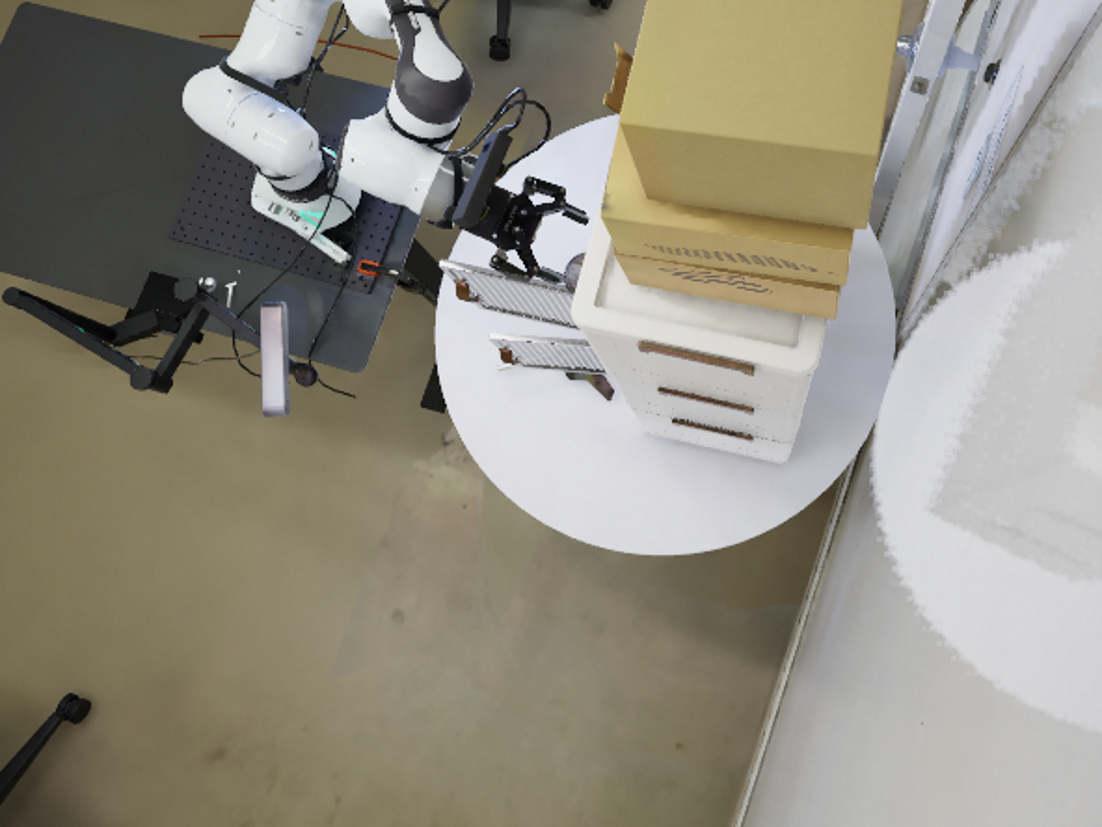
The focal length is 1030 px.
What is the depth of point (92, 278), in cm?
212.0
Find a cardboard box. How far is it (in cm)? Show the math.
Position in the image: (812, 54)
Opposite edges: (644, 11), (894, 52)
Size in pixels = √((894 − 644)² + (52 − 11)²) = 253 px
Actual size ≈ 21.3 cm
Distance from the camera = focal length × actual size / size in pixels = 1030 × 21.3 / 253 = 86.7 cm
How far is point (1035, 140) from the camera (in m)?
1.061
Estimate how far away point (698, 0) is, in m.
0.870
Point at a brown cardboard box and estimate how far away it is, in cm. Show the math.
Position in the image: (752, 291)
Opposite edges: (619, 265), (839, 303)
Size in pixels = √((839 − 619)² + (303 − 265)²) = 223 px
Actual size ≈ 24.5 cm
Distance from the camera = focal length × actual size / size in pixels = 1030 × 24.5 / 223 = 113.2 cm
